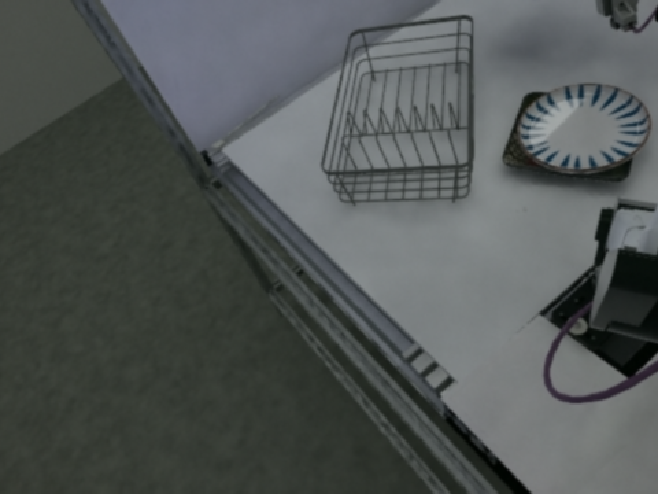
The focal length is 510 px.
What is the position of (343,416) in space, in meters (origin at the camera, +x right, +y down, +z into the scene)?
(0.042, 0.494, 1.474)

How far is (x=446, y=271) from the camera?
0.797 m

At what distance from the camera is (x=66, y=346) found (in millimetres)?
1866

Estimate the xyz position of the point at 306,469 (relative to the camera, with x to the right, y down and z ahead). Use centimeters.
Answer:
(-6.3, 62.3, 141.2)

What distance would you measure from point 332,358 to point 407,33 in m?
0.858

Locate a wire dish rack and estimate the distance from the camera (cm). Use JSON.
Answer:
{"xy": [395, 26], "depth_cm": 102.1}

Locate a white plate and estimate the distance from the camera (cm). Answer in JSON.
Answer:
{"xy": [613, 137], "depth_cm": 83.0}

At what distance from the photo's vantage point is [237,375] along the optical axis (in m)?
1.631

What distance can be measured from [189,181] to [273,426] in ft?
3.904

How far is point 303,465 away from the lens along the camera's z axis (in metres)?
1.420

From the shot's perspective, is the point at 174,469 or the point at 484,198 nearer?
the point at 484,198

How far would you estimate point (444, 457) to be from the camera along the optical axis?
0.738 metres

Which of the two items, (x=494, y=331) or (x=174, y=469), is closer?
(x=494, y=331)

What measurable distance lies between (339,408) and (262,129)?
84.5 centimetres

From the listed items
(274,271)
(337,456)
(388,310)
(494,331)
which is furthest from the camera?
(337,456)

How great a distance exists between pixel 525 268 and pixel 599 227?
157 mm

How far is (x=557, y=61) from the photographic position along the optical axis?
101.3cm

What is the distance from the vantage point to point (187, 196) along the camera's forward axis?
7.165 feet

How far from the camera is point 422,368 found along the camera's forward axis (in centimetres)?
72.3
